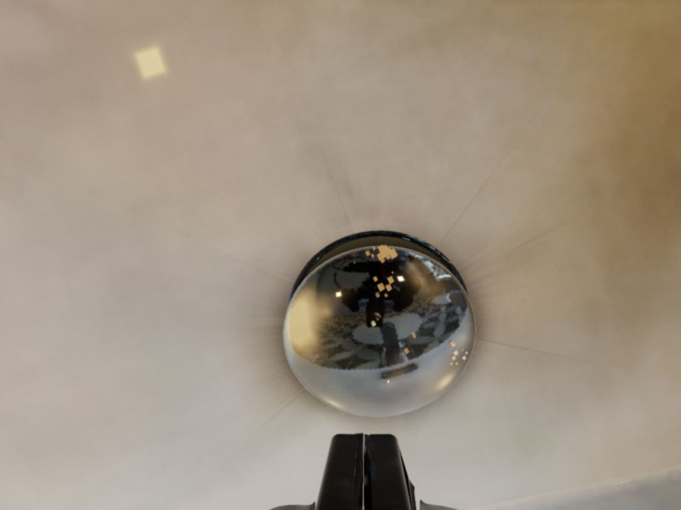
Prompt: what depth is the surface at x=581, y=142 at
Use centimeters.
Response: 16.7

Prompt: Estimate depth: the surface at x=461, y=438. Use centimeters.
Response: 20.5

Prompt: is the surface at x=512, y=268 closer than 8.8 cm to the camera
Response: No

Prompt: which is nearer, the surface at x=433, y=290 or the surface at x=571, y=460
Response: surface at x=433, y=290

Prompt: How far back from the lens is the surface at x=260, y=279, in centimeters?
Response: 19.1

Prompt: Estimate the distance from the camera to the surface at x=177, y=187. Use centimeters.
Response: 18.0

